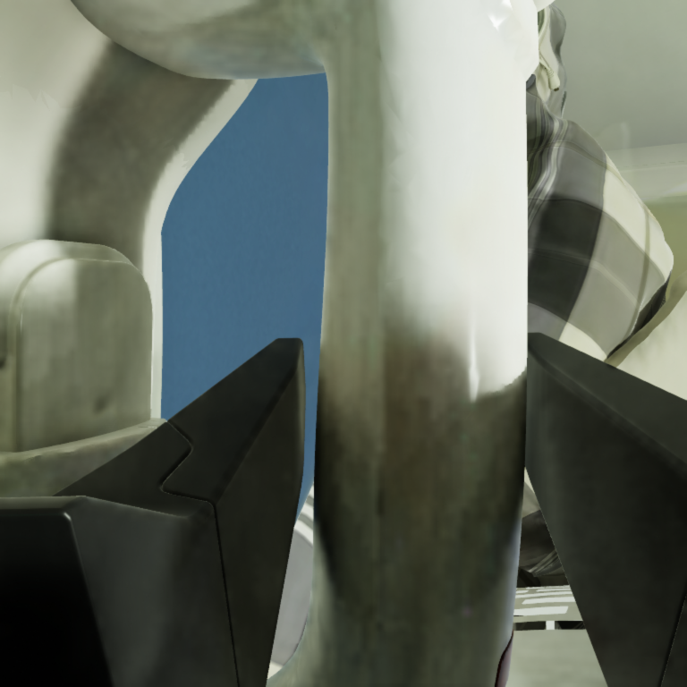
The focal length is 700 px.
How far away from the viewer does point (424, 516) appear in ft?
0.265

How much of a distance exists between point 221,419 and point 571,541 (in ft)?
0.153

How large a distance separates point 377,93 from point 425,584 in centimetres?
5.7

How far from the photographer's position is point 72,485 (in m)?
0.062

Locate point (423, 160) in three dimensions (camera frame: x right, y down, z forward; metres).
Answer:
(0.009, -0.021, 0.079)

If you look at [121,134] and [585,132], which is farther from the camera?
[585,132]

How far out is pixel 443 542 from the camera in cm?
8.1

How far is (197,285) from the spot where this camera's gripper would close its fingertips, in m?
0.146

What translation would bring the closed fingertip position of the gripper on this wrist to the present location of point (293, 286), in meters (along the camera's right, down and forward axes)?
(-0.029, -0.028, 0.191)

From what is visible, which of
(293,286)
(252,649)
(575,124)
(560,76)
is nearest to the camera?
(252,649)

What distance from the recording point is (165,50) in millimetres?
102

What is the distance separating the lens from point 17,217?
109 millimetres

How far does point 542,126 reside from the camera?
82.6 centimetres

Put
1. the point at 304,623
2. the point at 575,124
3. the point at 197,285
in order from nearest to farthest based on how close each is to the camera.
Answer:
the point at 197,285
the point at 304,623
the point at 575,124

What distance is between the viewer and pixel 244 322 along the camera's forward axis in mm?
269

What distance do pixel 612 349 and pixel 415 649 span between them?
2.288 ft

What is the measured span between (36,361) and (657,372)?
71.5 cm

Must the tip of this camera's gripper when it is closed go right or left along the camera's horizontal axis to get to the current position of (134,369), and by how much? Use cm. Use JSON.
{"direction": "left", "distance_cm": 4.5}

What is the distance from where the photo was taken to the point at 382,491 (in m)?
0.082

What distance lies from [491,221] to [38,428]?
0.073 m

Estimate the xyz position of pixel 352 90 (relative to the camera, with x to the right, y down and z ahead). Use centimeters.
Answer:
(0.1, -3.0, 8.3)

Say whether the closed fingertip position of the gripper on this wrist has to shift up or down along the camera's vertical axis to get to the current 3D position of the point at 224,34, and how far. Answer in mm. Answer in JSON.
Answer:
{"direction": "up", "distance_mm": 46}

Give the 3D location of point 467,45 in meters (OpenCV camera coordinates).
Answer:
(0.014, -0.034, 0.079)

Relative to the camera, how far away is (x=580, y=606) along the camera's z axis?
86mm

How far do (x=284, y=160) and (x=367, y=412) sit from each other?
0.227m

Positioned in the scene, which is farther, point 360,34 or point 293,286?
point 293,286
